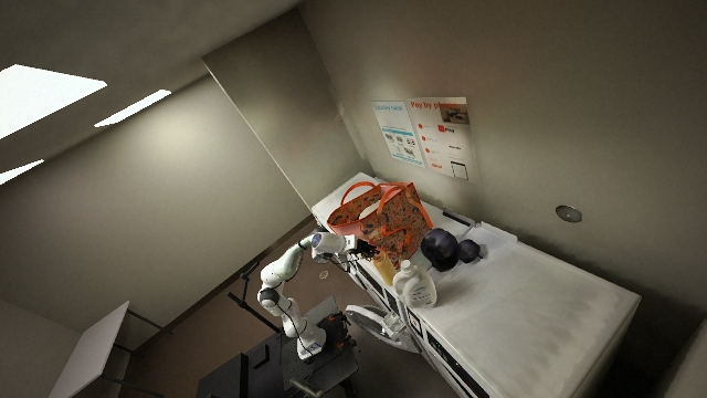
The image puts the white jug @ [422, 284] at a depth of 111 cm.
In this image, the depth of the yellow water bottle @ [382, 269] is roughly 129 cm.
Between the surface at [359, 100] and the surface at [352, 138], the one more in the foreground is the surface at [359, 100].
The camera depth at the surface at [647, 376] is 139 cm.
The surface at [297, 253] sits 126 cm from the camera.
From the surface at [316, 189] to the yellow water bottle @ [382, 269] it is 143 cm.
From the camera's viewpoint, the farther of the surface at [316, 189] and the surface at [641, 328] is the surface at [316, 189].
